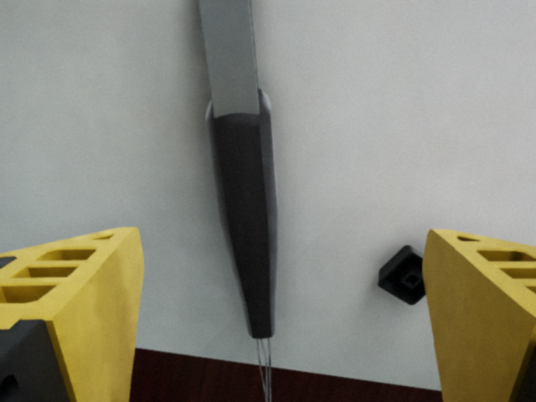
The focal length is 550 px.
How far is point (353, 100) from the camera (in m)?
0.17
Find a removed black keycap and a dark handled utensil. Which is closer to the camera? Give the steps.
Removed black keycap: pixel (406, 272), depth ≈ 19.3 cm
Dark handled utensil: pixel (255, 241), depth ≈ 16.3 cm
Comparison: 16.3 < 19.3
Closer to the camera: dark handled utensil
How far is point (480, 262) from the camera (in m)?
0.11
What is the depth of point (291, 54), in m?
0.16
